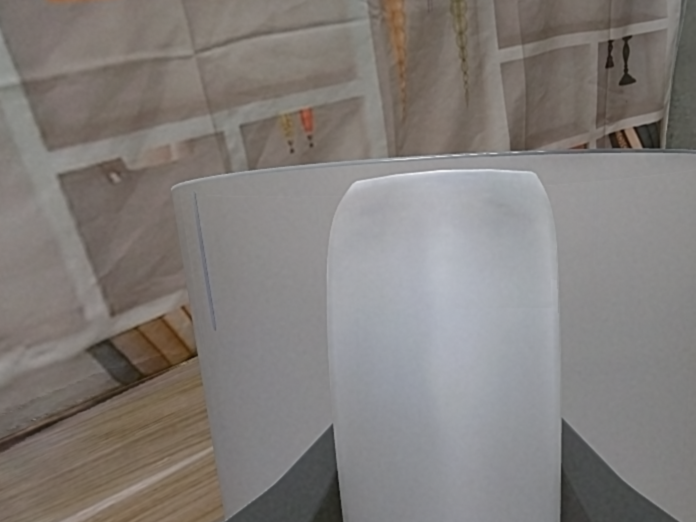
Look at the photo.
Q: Need depth of pixel (390, 361) from the camera. (in millimeters)
A: 81 millimeters
Q: Need depth of pixel (455, 230) from the camera. (in millimeters)
A: 89 millimeters
Q: Need depth of pixel (110, 412) from the camera. (in millimeters)
A: 623 millimeters
